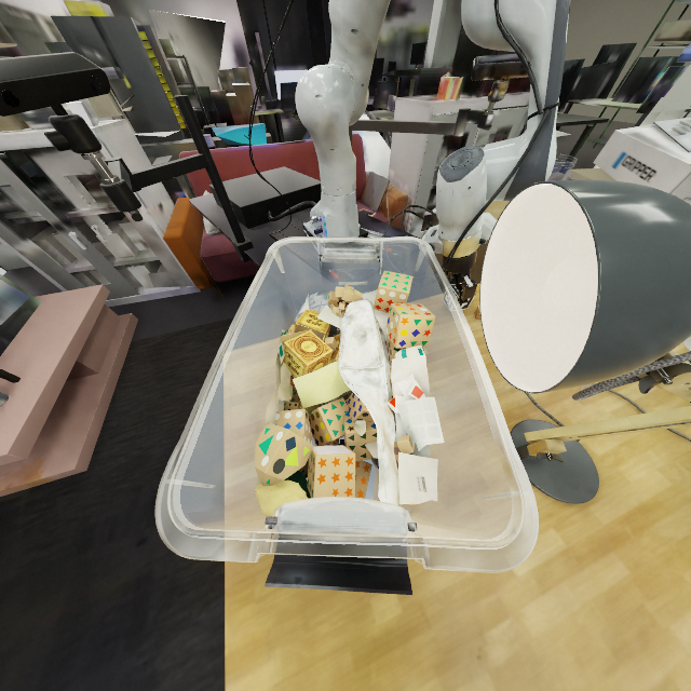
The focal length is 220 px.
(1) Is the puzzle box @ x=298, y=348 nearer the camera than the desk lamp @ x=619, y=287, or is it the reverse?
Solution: the desk lamp
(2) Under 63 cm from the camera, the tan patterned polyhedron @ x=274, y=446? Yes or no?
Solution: yes
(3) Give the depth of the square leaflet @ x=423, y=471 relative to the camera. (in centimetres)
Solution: about 30.2 cm
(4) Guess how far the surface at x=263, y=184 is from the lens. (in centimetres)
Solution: about 108.3 cm
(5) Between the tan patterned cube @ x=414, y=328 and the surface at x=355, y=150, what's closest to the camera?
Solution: the tan patterned cube @ x=414, y=328
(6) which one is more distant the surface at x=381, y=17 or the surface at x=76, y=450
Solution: the surface at x=76, y=450
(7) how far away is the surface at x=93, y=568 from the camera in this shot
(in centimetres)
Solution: about 87.9 cm
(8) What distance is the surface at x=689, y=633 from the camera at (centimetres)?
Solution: about 30.0 cm
